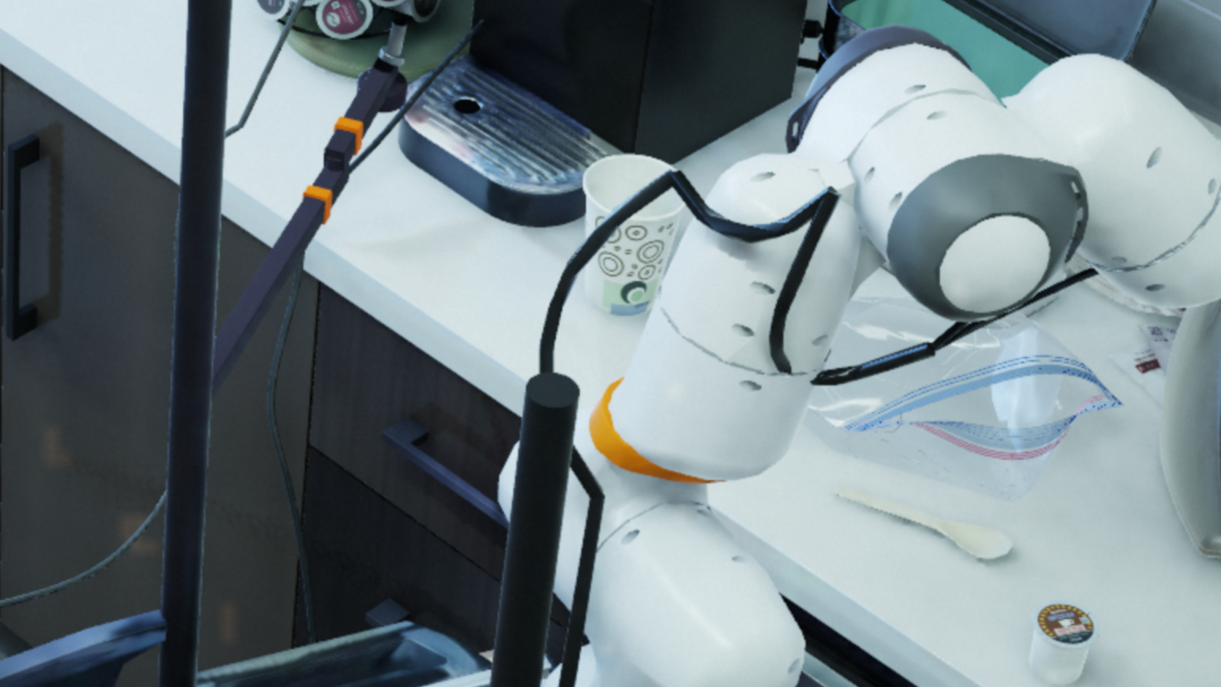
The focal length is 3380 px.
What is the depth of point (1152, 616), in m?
2.56
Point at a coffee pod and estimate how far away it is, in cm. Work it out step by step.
Pixel: (1062, 635)
Edges: (1062, 685), (1066, 600)
Apparent span = √((1066 - 1062)² + (685 - 600)²) = 85 px
Actual span ≈ 6.2 cm
Distance = focal length · actual span / apparent span = 3380 · 6.2 / 85 = 246.5 cm
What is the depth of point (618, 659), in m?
2.09
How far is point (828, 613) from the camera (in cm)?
257.5
